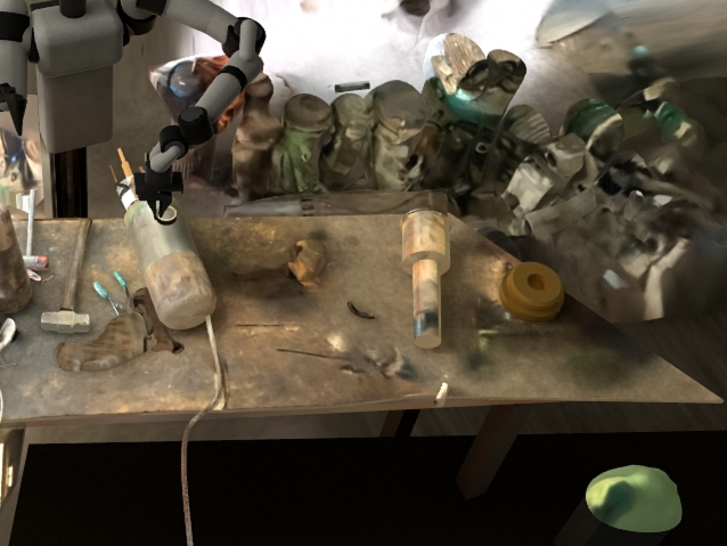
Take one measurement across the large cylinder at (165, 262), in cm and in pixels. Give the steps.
True size ≈ 12.9 cm
Edge pixels: (142, 271), (196, 251)
Size in pixels = √((196 - 142)² + (271 - 251)²) = 58 px
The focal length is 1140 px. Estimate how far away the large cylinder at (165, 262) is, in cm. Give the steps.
Distance = focal length · true size / size in pixels = 1140 · 12.9 / 58 = 253.6 cm
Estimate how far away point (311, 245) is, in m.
2.717
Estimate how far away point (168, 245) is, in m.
2.536
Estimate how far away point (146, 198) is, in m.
2.415
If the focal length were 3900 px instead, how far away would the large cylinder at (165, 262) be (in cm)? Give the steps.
Distance = focal length · true size / size in pixels = 3900 · 12.9 / 58 = 867.4 cm
